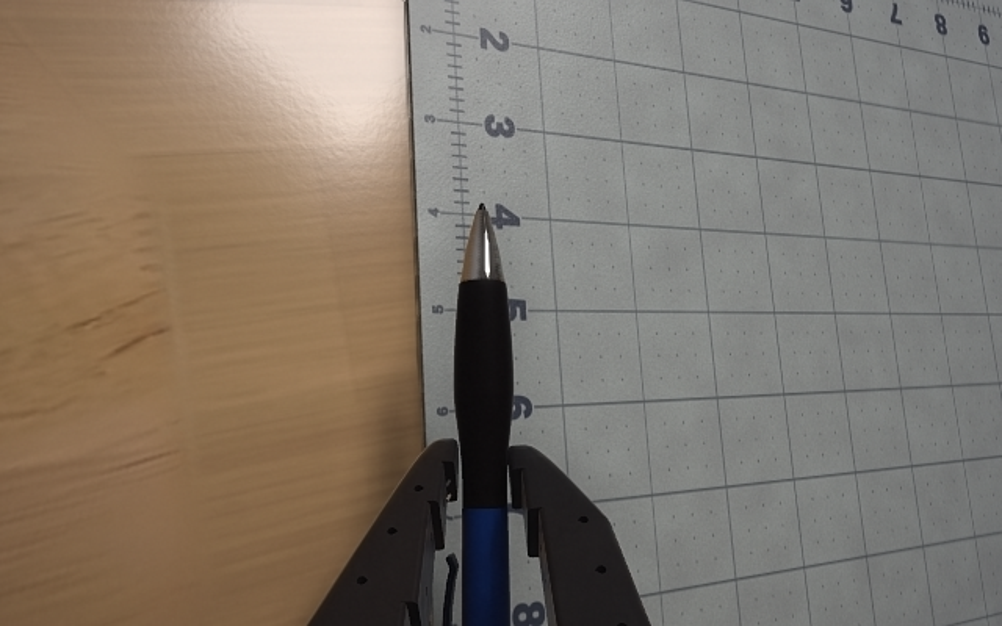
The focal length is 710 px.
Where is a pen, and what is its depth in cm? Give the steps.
Pixel: (492, 349)
Edge pixels: (455, 414), (511, 414)
Apparent size = 511 − 455 = 56 px
Physical size ≈ 1.1 cm
Depth = focal length × physical size / apparent size = 710 × 1.1 / 56 = 13.9 cm
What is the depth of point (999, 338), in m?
0.26
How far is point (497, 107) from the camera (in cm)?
19.3
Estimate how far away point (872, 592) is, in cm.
21.7
